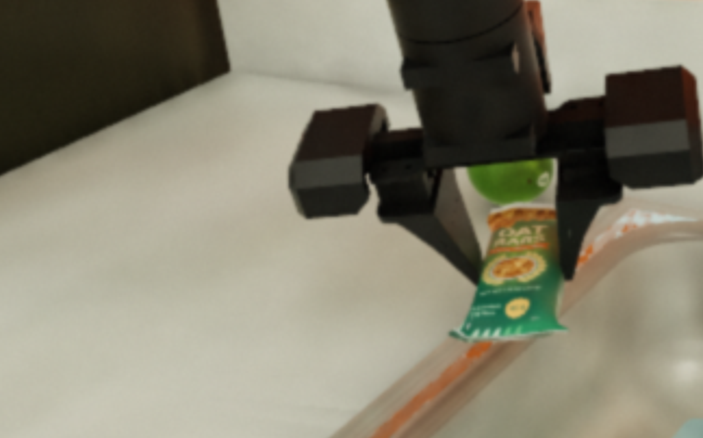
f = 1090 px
The green bar located at <515, 300> or the point at <369, 228>, which one's closer? Tell me briefly.
The green bar located at <515, 300> sits closer.
The point at <142, 345> or the point at <237, 226>, which one's closer? Tell me briefly.
The point at <142, 345> sits closer.
The point at <70, 181> or the point at <678, 378>, which one's closer? Tell me briefly.
The point at <678, 378> sits closer.
What is the distance between the point at <589, 417> and the green bar located at <515, 300>, measured point to point? In millimeters, please. Tell me briefly.
I get 207 millimetres.
Estimate the camera's range to the point at <589, 417>. In millimeters, please. Tell me briefly.
Close to 683 millimetres.
